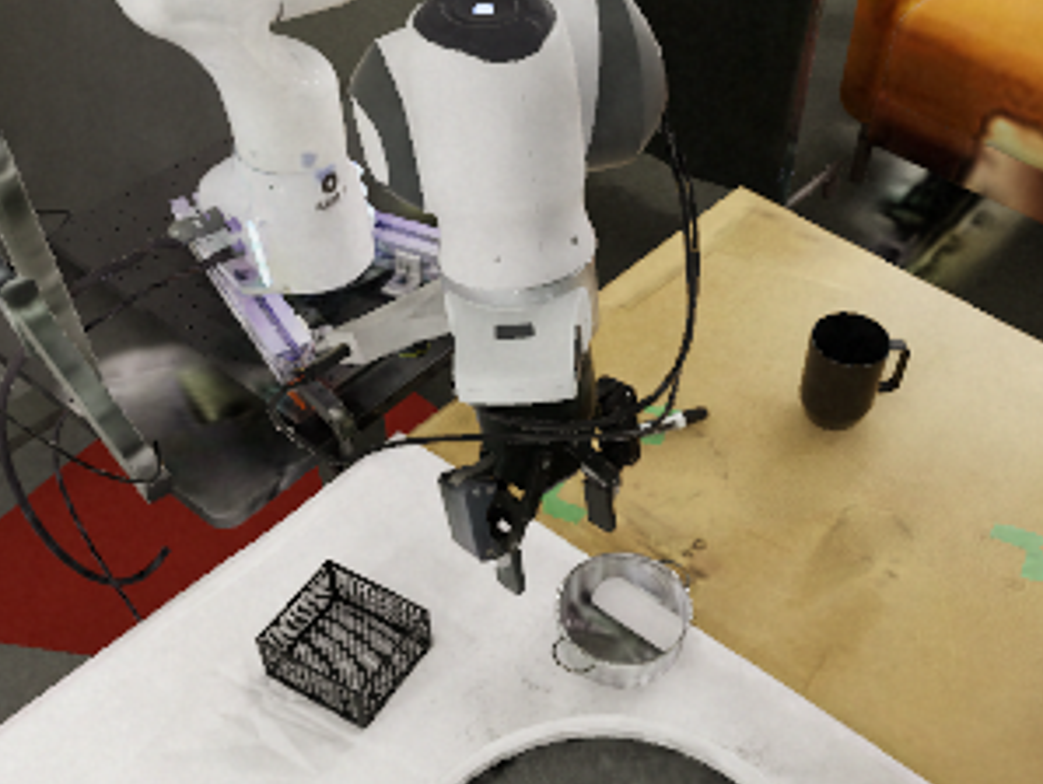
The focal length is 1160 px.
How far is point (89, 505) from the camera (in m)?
2.042
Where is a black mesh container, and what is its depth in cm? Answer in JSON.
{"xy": [365, 712], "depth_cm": 97.8}
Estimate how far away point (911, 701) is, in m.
1.040
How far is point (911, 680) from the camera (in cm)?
105.3
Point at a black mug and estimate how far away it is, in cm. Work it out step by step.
Location: (852, 351)
Opposite edges: (831, 430), (868, 318)
Size in pixels = √((868 - 831)² + (430 - 318)²) = 118 px
Real size ≈ 12.2 cm
Depth = focal length · real size / size in pixels = 1160 · 12.2 / 118 = 119.9 cm
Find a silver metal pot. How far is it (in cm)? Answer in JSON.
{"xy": [603, 635], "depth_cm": 106.6}
